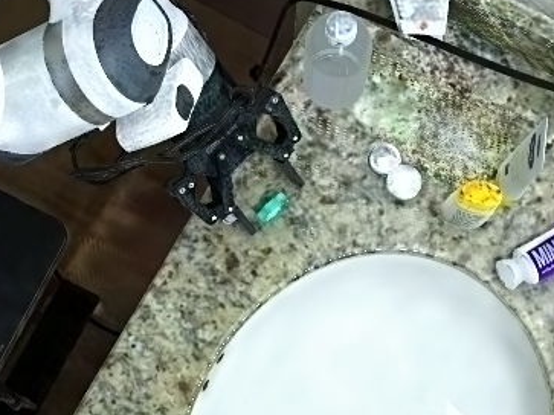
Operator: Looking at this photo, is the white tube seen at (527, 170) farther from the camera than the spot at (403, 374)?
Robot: No
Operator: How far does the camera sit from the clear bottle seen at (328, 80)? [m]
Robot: 1.16 m
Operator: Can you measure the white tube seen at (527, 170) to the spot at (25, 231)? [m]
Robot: 0.56 m
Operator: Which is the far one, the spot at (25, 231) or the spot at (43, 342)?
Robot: The spot at (43, 342)
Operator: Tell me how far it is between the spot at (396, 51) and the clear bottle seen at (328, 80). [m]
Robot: 0.14 m
